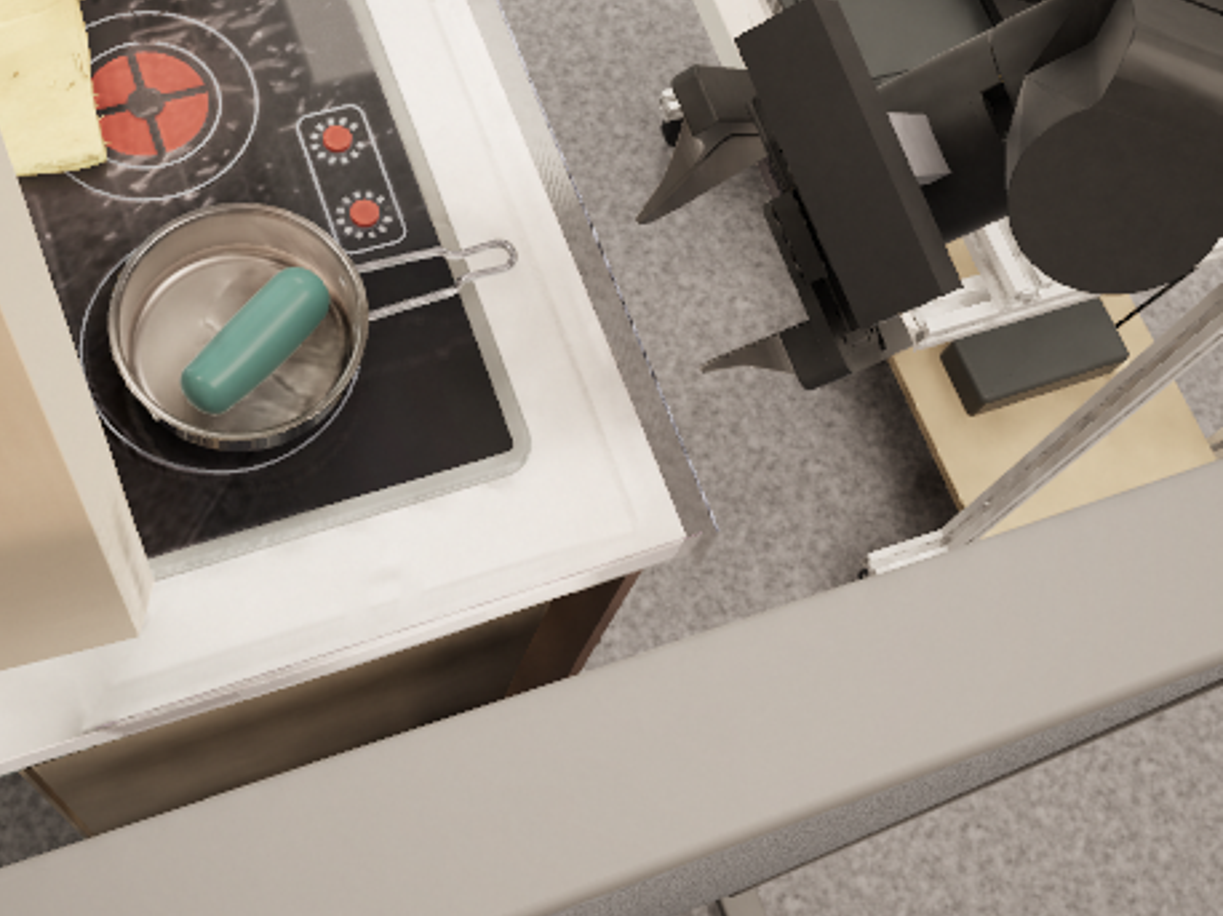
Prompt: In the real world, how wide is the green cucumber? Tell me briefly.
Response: 1.0 inches, roughly.

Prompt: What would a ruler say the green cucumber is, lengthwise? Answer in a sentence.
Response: It's about 2.7 inches long.

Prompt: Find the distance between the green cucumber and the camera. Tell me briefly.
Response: Looks like 23.1 inches.

